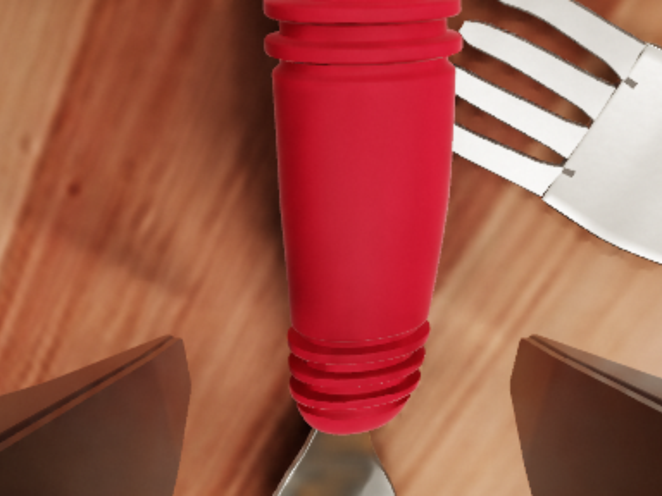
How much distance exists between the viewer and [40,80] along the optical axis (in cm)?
12.4

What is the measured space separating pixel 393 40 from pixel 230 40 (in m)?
0.031

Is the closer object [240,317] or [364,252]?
[364,252]

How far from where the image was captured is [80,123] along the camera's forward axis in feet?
0.412

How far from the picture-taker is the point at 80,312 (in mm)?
139

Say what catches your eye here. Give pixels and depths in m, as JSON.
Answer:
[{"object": "utensil", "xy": [362, 61], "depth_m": 0.094}]

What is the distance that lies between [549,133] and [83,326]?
8.2cm

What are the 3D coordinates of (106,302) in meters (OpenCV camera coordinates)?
(-0.037, 0.009, 0.138)

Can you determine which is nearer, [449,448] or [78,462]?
[78,462]

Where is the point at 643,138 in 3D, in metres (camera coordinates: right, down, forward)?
(0.043, -0.015, 0.113)

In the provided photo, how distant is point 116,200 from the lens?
0.130m

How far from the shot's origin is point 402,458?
14.2 centimetres

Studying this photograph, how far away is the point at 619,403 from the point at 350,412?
0.049 metres

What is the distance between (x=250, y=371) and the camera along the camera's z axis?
139mm

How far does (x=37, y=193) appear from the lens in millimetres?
131

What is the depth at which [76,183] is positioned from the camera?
130 mm

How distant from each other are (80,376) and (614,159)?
2.99 inches

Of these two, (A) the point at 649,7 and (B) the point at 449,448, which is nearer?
(A) the point at 649,7
